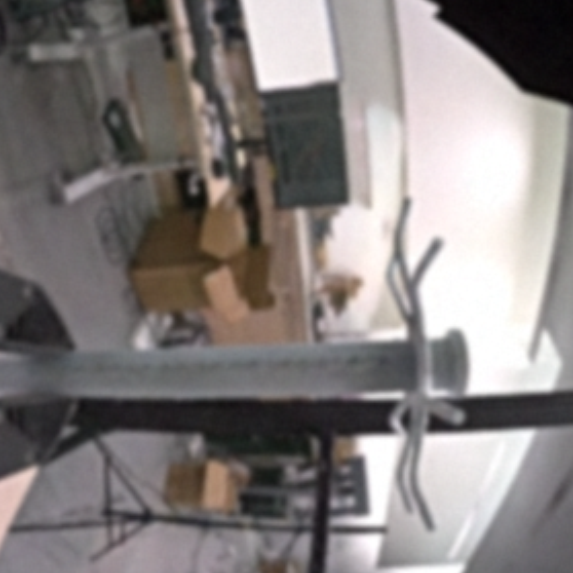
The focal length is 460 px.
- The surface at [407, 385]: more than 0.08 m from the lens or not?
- yes
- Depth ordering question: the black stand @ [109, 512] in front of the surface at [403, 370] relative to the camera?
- no
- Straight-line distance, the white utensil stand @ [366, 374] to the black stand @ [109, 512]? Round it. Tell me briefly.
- As the crow flies, the white utensil stand @ [366, 374] to the black stand @ [109, 512] is 1.6 m.
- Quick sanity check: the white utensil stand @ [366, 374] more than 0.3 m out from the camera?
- no
